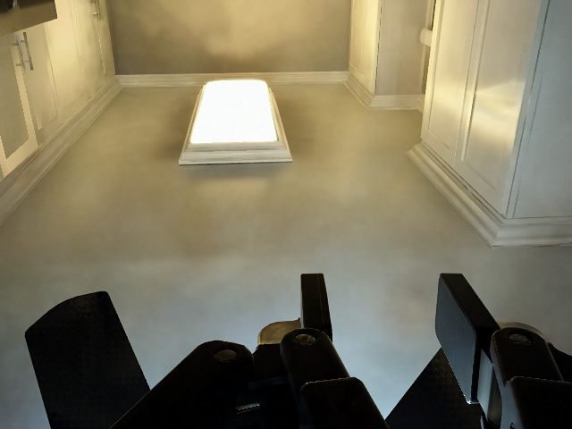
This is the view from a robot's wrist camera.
What's the depth to the spot at (288, 334) in centimeters? Round it.
Answer:
12 centimeters.
What's the depth to the spot at (317, 318) in centimeters? Round it.
Answer:
14 centimeters.
What's the depth to the spot at (454, 298) in centimeters? Round it.
Answer:
15 centimeters.
